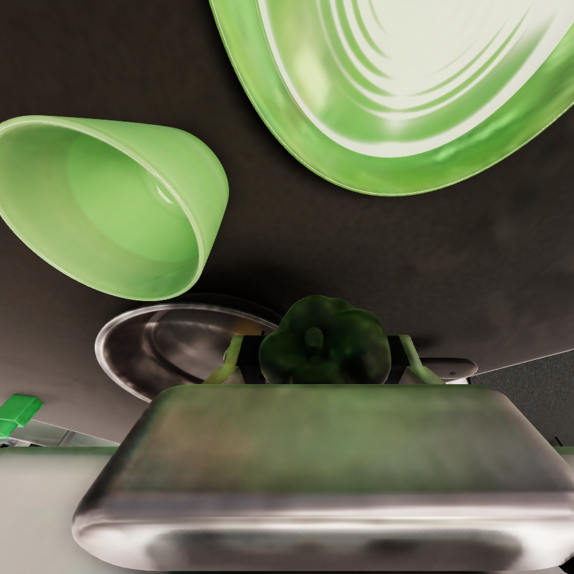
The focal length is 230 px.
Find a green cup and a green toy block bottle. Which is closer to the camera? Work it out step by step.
Green cup: pixel (80, 183), depth ≈ 11.2 cm
Green toy block bottle: pixel (23, 407), depth ≈ 35.4 cm
Compare the depths: 11.2 < 35.4
Closer: green cup
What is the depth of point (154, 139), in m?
0.091
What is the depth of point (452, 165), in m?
0.137
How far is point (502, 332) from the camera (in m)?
0.260
